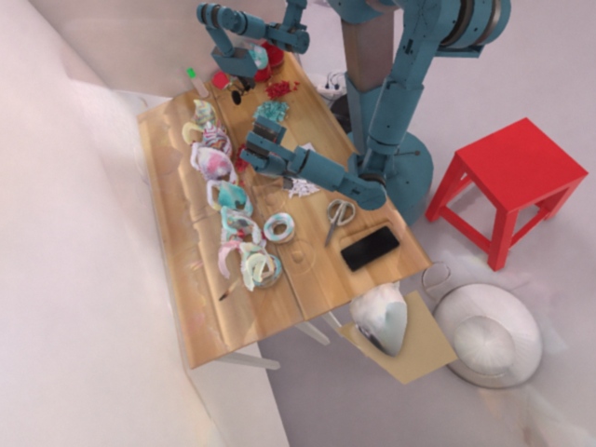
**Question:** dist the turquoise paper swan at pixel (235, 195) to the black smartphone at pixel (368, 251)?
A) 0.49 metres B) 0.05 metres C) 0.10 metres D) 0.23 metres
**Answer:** A) 0.49 metres

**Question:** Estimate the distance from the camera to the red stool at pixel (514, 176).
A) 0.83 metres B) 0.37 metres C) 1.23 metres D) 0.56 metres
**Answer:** C) 1.23 metres

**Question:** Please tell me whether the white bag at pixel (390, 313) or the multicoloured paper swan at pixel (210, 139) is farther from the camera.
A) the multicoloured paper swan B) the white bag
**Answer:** A) the multicoloured paper swan

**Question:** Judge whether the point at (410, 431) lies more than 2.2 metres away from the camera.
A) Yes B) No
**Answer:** B) No

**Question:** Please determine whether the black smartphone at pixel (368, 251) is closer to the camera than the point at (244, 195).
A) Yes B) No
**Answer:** A) Yes

